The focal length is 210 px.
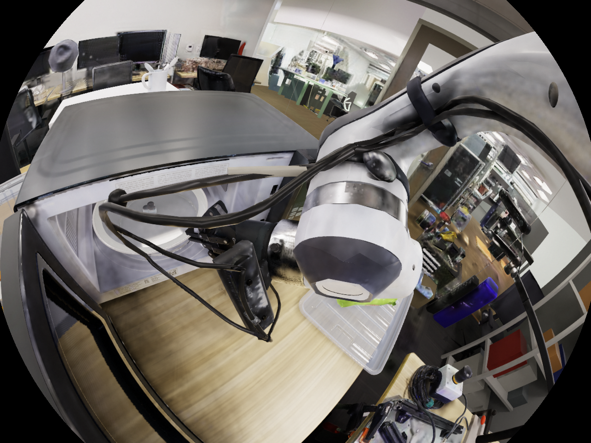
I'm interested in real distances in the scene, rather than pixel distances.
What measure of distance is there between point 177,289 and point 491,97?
0.467 m

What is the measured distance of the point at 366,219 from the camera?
0.132 meters

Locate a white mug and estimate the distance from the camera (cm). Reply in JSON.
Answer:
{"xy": [157, 81], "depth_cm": 49.4}

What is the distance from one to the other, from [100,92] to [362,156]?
38.98 inches

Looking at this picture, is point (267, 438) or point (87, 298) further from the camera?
point (267, 438)

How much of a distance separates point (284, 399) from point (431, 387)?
38.2 cm

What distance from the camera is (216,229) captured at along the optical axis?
0.305 m

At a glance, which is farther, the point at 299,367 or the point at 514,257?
the point at 514,257

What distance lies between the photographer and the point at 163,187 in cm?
9.6

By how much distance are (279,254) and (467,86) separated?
0.241m

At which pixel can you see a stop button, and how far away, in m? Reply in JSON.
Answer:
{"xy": [450, 378], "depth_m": 0.310}

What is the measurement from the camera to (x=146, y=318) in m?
0.266

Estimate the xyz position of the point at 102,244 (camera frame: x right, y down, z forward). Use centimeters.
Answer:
(-34.6, 4.2, 26.5)

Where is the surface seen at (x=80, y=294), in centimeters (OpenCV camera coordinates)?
(-26.2, 8.9, 14.8)

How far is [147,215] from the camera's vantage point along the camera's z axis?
3.24 inches

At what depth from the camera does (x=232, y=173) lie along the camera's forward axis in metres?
0.107

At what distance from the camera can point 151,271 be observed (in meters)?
0.280

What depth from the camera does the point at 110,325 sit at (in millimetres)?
206

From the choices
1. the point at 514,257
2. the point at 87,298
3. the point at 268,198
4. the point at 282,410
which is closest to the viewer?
the point at 268,198
